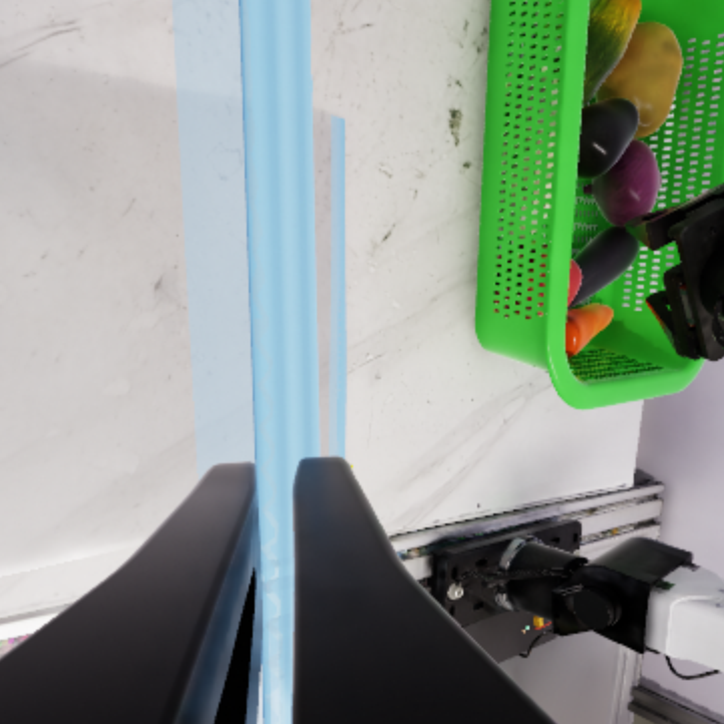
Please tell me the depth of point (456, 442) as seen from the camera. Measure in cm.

65.0

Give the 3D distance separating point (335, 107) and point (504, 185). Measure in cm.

15.6

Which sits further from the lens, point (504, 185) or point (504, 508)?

point (504, 508)

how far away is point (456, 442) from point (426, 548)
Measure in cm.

9.5

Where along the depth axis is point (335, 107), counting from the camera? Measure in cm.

52.9

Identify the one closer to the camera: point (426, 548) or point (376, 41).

point (376, 41)

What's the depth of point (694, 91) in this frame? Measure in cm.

71.1

